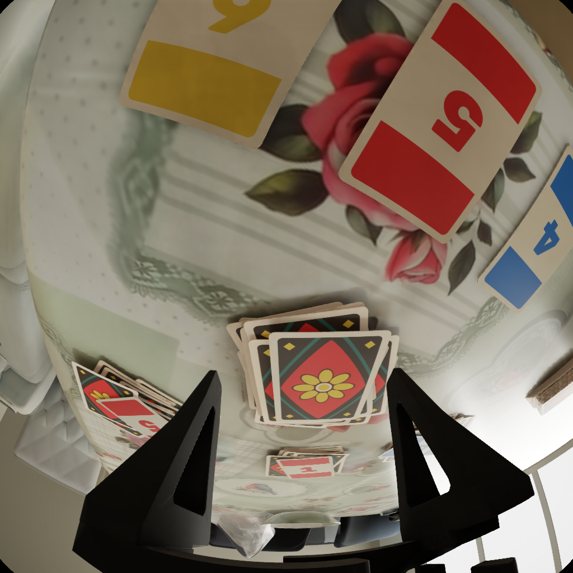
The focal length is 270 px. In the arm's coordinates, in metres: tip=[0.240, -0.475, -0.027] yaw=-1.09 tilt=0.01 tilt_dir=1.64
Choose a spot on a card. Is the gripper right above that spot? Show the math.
Card: at (477, 106)
Where the gripper would land: (305, 359)
Offset right in the image ~ 0.057 m
Offset up in the image ~ 0.112 m
Image right, in the arm's axes = (cos(yaw), sin(yaw)) = (cos(-1.09), sin(-1.09)) = (0.462, -0.887)
Image up, in the arm's axes = (-sin(yaw), cos(yaw)) = (0.887, 0.462)
Move = offset right * image right + offset up * image up = 0.057 * (0.462, -0.887) + 0.112 * (0.887, 0.462) = (0.126, 0.001) m
Target = tip + move = (0.240, -0.475) + (0.126, 0.001) = (0.366, -0.474) m
Distance to move = sqrt(0.126**2 + 0.001**2) = 0.126 m
Lined up (within 0.02 m)? 0.126 >= 0.02, so no
